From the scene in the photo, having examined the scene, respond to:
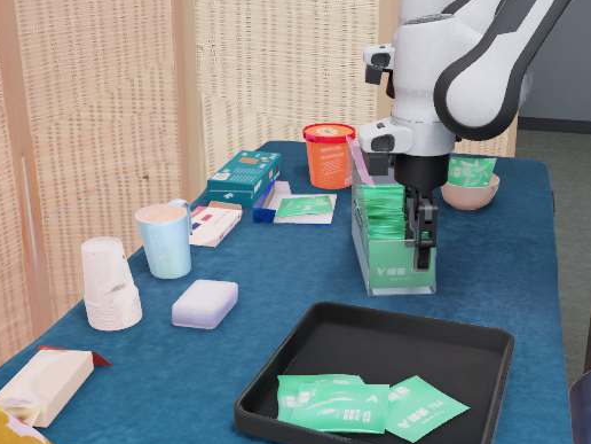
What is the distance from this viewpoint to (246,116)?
7.048 feet

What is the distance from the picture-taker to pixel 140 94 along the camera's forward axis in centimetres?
207.0

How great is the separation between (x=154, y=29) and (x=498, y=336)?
1.378 meters

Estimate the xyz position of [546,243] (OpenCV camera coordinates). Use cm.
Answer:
(43.8, 3.9, 133.9)

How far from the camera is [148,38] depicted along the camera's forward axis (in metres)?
2.042

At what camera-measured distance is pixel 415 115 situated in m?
0.996

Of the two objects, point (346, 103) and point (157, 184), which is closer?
point (346, 103)

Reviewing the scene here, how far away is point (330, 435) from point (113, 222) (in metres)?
1.407

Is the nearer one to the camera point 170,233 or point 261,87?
point 170,233

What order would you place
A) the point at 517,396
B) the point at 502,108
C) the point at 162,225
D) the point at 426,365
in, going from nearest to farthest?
the point at 502,108
the point at 517,396
the point at 426,365
the point at 162,225

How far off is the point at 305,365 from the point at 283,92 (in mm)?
1208

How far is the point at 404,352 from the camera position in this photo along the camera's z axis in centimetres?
102.1

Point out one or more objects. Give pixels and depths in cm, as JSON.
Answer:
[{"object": "green packet", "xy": [416, 410], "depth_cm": 89.5}, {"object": "yellow snack package", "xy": [16, 439], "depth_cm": 80.1}, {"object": "light blue pitcher", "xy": [175, 225], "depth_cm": 120.5}, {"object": "cream bowl", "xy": [472, 197], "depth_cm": 146.1}, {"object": "black tray", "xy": [329, 337], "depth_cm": 106.0}]

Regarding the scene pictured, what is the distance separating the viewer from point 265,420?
853 millimetres

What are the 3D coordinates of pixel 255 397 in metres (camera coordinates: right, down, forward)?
(-0.045, 0.201, 0.917)

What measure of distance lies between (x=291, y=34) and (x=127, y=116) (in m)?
0.476

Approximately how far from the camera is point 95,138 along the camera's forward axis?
199.9cm

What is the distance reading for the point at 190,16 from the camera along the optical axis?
2099mm
